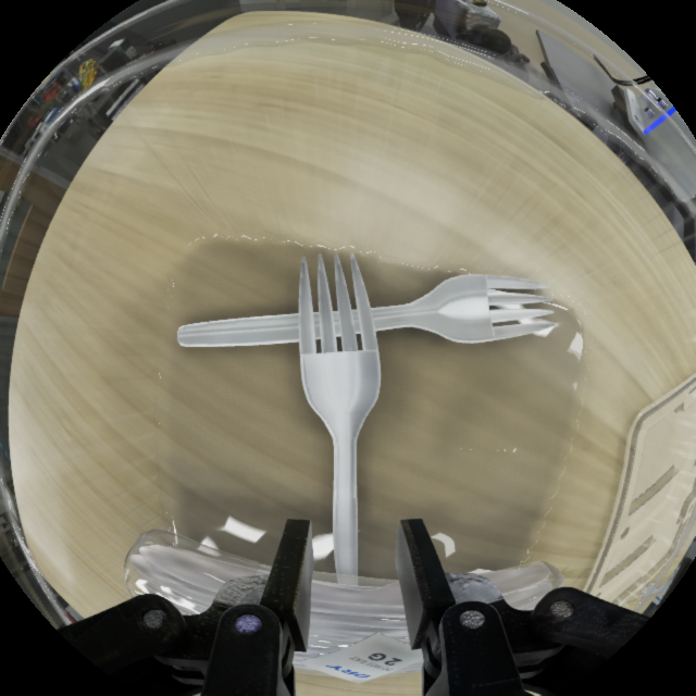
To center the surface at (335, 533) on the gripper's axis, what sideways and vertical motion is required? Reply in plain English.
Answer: It's 8 mm left and 13 mm down in the gripper's frame.
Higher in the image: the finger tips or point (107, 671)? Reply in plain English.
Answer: The finger tips are higher in the image.
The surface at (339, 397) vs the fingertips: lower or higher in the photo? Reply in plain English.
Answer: In the photo, the surface at (339, 397) appears higher than the fingertips.
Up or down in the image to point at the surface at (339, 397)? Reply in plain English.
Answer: Camera frame says up.
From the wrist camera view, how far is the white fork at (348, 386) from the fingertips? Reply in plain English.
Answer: Estimated at 55 mm.
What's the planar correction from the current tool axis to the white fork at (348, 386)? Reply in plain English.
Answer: It's 2 mm left and 50 mm up.
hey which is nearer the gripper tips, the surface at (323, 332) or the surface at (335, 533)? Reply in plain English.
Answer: Looks like the surface at (335, 533).
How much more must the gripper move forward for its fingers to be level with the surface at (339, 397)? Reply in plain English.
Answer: 22 mm more.
